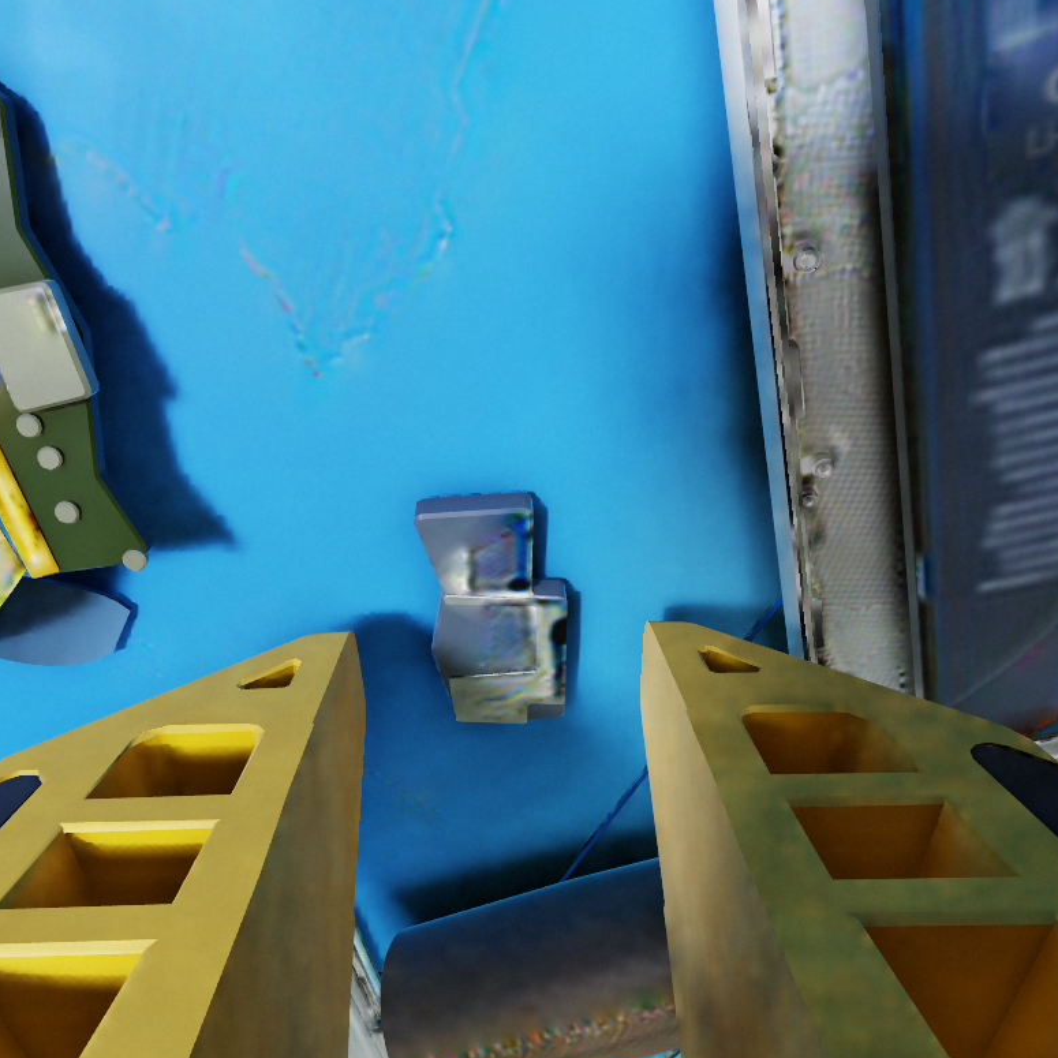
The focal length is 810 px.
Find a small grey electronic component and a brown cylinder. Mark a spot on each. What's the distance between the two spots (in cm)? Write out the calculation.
Small grey electronic component: at (520, 632), depth ≈ 9.6 cm
Brown cylinder: at (516, 1005), depth ≈ 11.2 cm
Offset in the image plane ≈ 5.6 cm
Depth offset = 11.2 − 9.6 = 1.6 cm
Straight-line distance = √(offset in the image plane² + depth offset²) = √(5.6² + 1.6²) = 5.8 cm
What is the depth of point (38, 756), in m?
0.065
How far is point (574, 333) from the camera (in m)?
0.081
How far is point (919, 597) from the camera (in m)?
0.089
